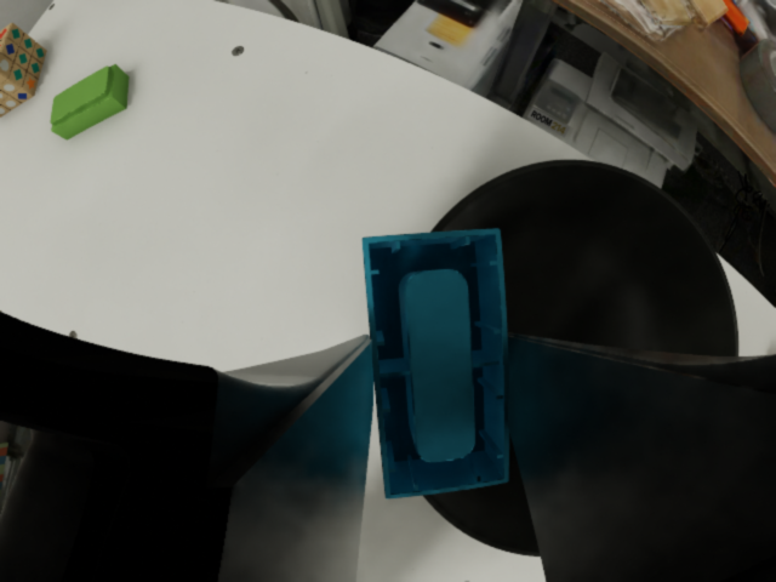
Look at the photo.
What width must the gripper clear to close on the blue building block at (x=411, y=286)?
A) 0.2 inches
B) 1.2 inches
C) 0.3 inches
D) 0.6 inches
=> B)
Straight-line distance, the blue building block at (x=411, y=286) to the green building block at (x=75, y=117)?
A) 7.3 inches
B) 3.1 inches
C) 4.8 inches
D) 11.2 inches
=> D)
